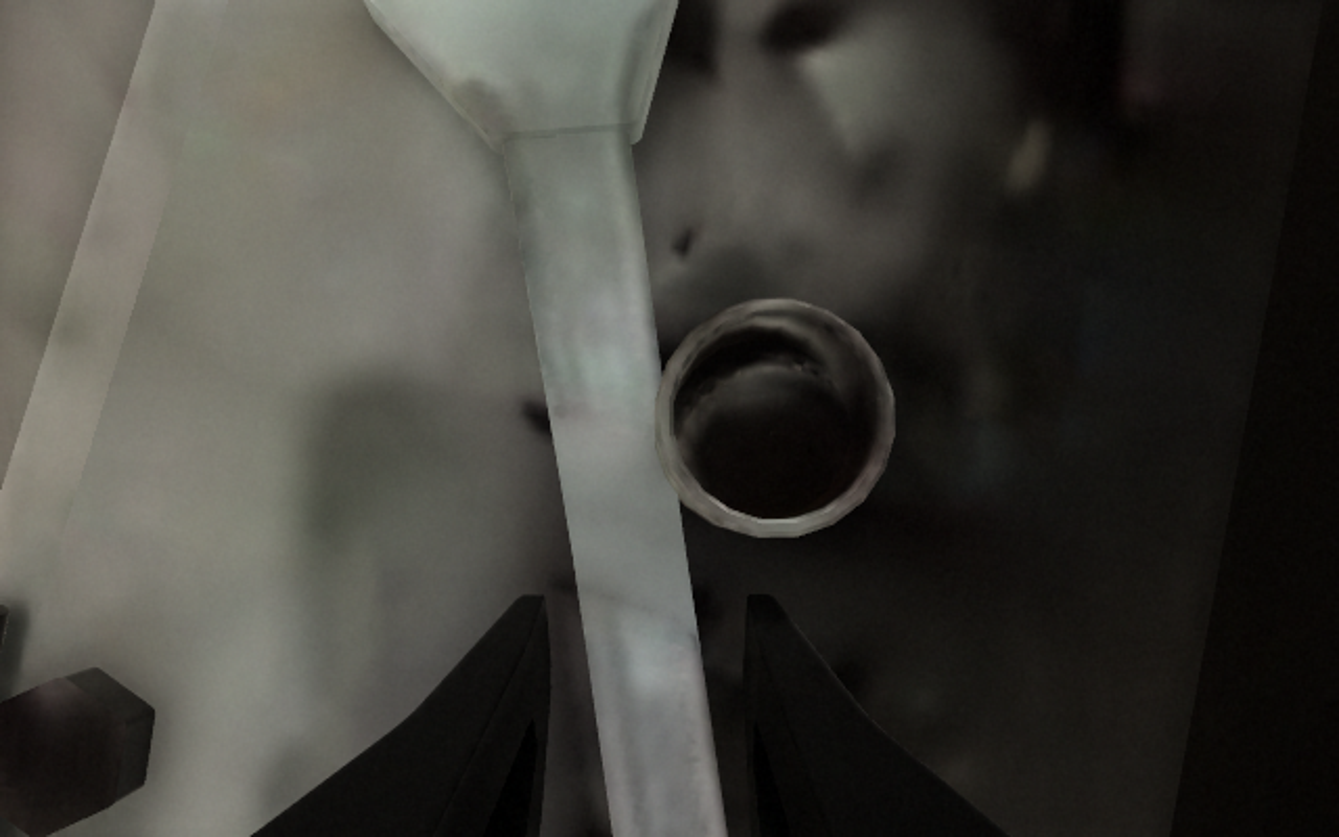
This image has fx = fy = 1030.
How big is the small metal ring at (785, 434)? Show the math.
Physical size ≈ 2.6 cm
Opposite edges: (655, 418), (894, 418)
Size in pixels = 894 - 655 = 239 px
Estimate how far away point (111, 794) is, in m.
0.119
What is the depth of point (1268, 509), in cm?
12.2
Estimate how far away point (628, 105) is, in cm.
13.0
